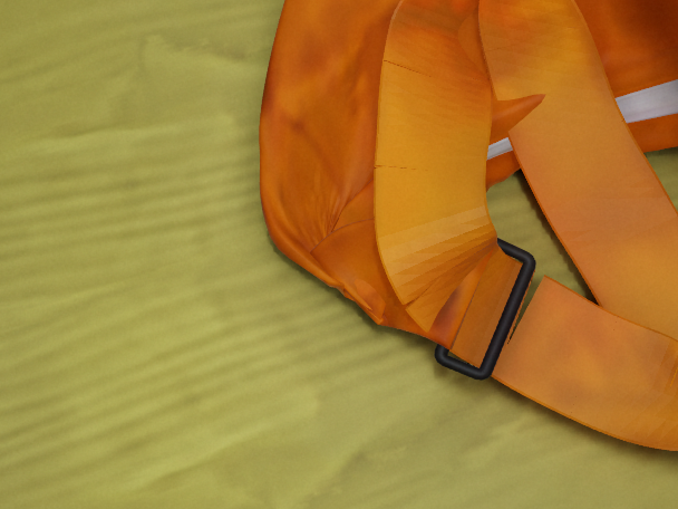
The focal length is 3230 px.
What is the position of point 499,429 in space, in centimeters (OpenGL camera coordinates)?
(5.3, -5.8, -106.5)

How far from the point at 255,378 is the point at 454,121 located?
0.11 meters

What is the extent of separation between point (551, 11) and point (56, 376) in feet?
0.67

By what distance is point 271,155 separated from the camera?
1085 mm

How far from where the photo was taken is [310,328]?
1.07m

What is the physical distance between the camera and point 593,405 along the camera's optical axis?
41.17 inches

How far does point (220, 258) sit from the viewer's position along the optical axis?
3.553ft

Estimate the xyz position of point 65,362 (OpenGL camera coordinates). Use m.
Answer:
(-0.091, -0.036, -1.072)

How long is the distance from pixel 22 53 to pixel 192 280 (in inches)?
3.97

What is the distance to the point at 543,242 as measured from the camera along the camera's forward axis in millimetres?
1084

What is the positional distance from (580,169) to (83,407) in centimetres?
18.2

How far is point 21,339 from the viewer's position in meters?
1.07

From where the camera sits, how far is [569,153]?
106.4cm

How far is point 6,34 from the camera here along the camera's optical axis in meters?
1.11

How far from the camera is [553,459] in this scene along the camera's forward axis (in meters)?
1.06

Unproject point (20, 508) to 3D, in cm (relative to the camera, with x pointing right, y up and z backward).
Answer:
(-10.4, -8.3, -105.8)

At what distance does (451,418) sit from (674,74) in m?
0.14

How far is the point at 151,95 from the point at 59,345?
0.305 feet
